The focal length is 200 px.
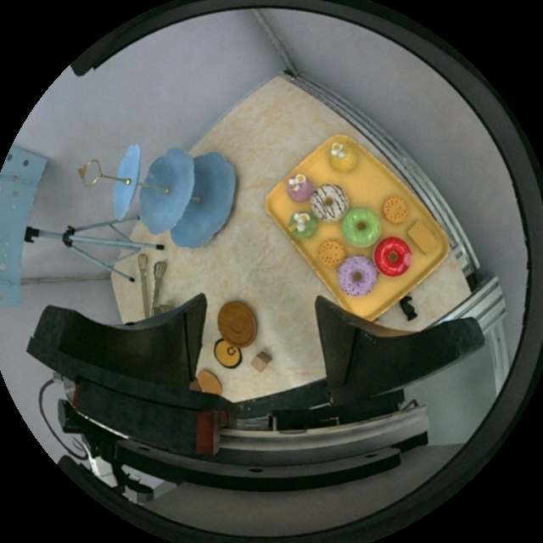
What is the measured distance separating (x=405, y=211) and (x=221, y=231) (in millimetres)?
385

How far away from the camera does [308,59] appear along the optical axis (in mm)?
295

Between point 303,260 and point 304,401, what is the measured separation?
0.31 m

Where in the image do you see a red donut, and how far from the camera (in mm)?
(391, 246), 272 mm

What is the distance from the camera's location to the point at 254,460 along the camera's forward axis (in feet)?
0.08

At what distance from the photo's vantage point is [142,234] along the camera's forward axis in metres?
0.62

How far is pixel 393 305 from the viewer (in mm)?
298

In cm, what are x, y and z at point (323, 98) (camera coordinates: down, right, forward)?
(-42.2, 12.7, 34.5)

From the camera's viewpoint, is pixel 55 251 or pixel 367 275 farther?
pixel 55 251

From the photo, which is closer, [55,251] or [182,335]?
[182,335]

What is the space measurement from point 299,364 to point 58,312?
405mm

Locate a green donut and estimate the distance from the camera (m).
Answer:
(367,232), 0.288 m

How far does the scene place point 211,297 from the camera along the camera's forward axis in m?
0.47

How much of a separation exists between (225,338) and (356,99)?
25.46 inches

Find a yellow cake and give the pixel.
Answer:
(344, 162)

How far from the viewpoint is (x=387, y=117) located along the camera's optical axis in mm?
272

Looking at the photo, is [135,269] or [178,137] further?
[135,269]

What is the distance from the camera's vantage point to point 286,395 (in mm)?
387

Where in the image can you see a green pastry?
(299, 223)

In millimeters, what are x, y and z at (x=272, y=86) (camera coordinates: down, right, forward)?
(-507, 4, 381)

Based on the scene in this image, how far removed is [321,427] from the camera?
0.170ft
